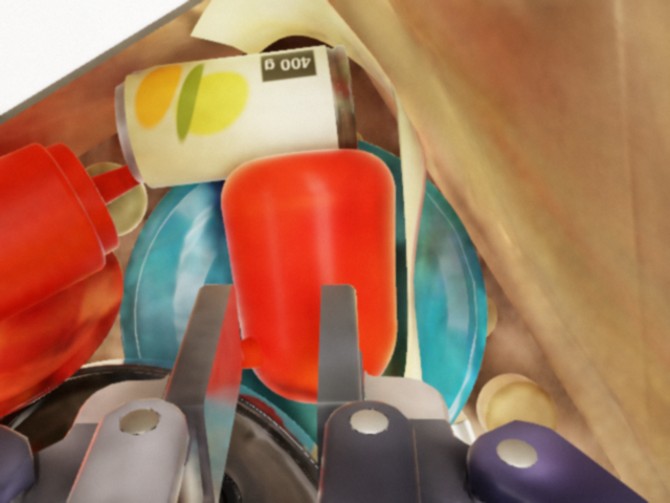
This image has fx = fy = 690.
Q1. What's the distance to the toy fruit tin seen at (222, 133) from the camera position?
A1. 16 centimetres.

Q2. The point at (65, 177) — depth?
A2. 16 centimetres.

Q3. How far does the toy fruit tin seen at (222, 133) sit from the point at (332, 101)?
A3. 3 centimetres.

